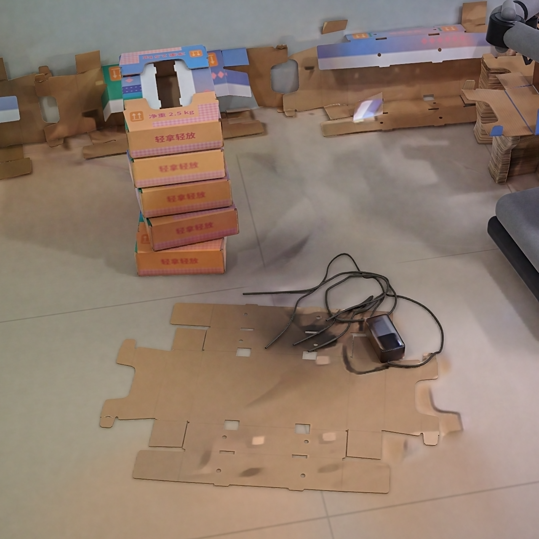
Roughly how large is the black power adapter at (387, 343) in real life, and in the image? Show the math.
True size ≈ 13.7 cm
Edge pixels: (373, 316), (396, 360)
Size in the image = √((396 - 373)² + (360 - 316)²) = 50 px
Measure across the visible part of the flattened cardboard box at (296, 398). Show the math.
True size ≈ 71.9 cm
Edge pixels: (130, 391), (415, 403)
Size in the image = √((415 - 130)² + (403 - 391)²) = 285 px
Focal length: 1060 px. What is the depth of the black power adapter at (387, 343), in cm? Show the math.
Depth = focal length · true size / size in the image = 1060 · 13.7 / 50 = 290.4 cm
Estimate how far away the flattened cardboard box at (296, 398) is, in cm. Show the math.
Depth = focal length · true size / size in the image = 1060 · 71.9 / 285 = 267.4 cm
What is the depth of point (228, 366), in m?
2.76
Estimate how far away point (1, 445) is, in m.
2.60
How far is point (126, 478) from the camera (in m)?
2.51
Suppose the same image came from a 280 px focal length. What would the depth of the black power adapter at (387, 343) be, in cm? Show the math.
Depth = focal length · true size / size in the image = 280 · 13.7 / 50 = 76.7 cm
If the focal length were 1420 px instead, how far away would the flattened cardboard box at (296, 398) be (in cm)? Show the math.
Depth = focal length · true size / size in the image = 1420 · 71.9 / 285 = 358.2 cm
